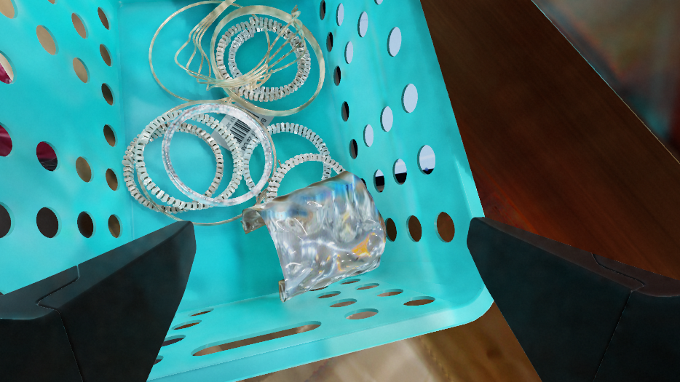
1. How much distance separates the camera from the gold wavy bangle at x=223, y=6?
Estimated at 0.27 m.
2. Estimate the camera's range to pixel x=293, y=107.
Roughly 0.28 m.
3. How far away does the silver beaded bangle at x=170, y=201 sit from the point where this was shot?
Maybe 0.21 m.
4. Given the silver beaded bracelet at x=221, y=67 and the clear glittery bangle at x=171, y=172, return the one closer to the camera.
It looks like the clear glittery bangle is nearer.
5. Looking at this photo, is pixel x=281, y=87 or the silver crinkled cuff at x=345, y=221 farther from where the picture was taken?
Pixel x=281, y=87 is the farther one.
6. How far does pixel x=435, y=256 lie from the point of view of this shot?
It's about 0.18 m away.
